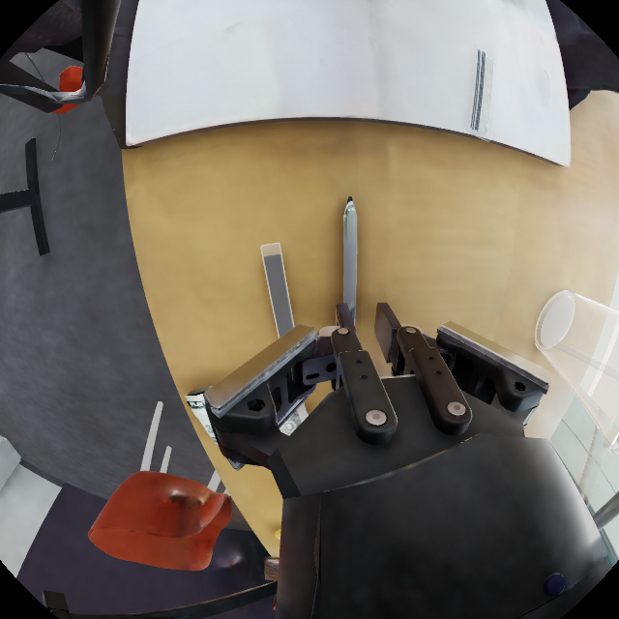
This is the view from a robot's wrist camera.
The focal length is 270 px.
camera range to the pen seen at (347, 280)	16.2cm.
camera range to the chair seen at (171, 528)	60.4cm.
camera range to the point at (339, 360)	10.0cm.
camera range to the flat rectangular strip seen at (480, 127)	11.0cm.
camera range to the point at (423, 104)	11.1cm.
